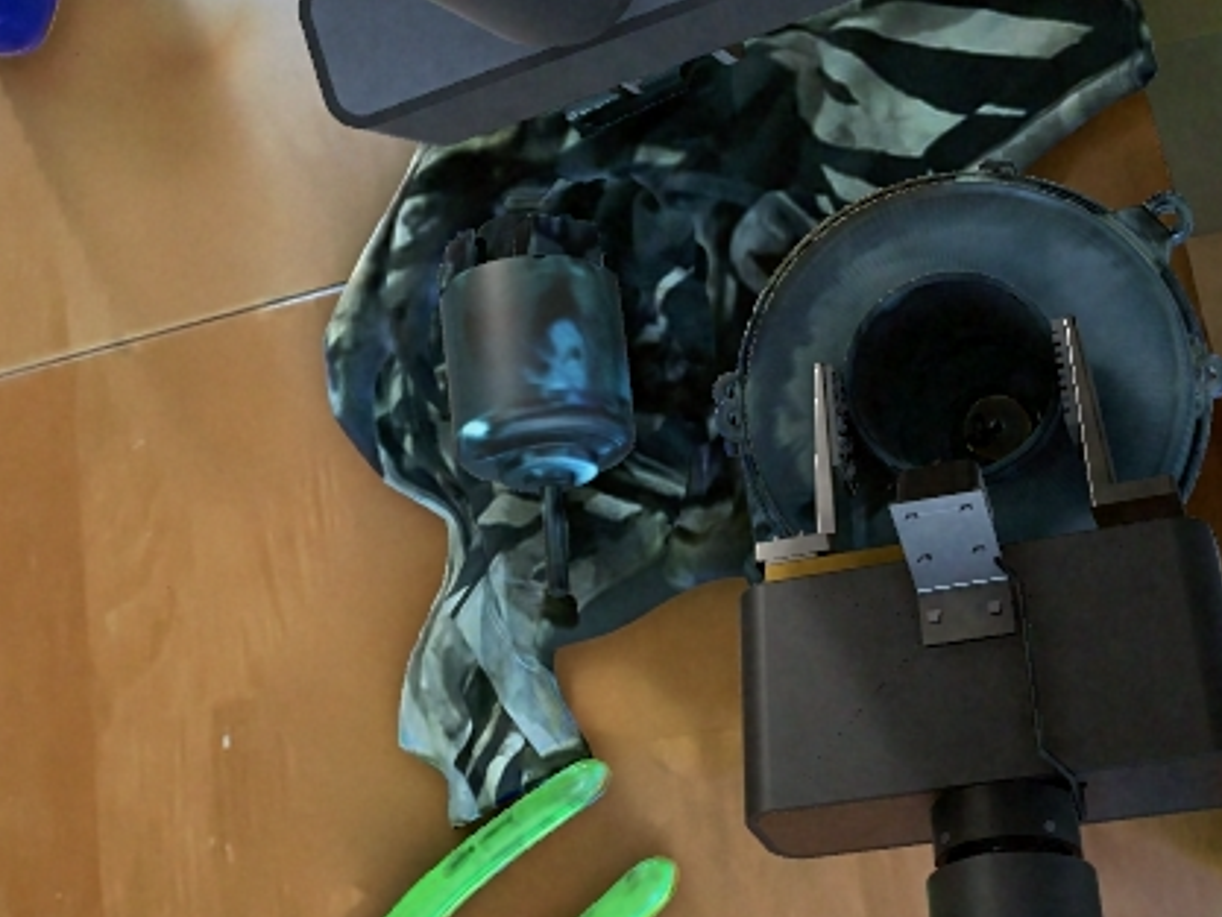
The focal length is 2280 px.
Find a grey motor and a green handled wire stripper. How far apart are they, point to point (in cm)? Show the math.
Grey motor: at (511, 297), depth: about 81.8 cm
Green handled wire stripper: at (464, 862), depth: about 83.0 cm
Offset across the image: about 20.7 cm
Depth offset = 83.0 - 81.8 = 1.2 cm
Total distance = sqrt(offset across the image^2 + depth offset^2) = sqrt(20.7^2 + 1.2^2) = 20.7 cm
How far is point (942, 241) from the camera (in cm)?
77.2
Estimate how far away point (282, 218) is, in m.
0.960
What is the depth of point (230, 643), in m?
0.905
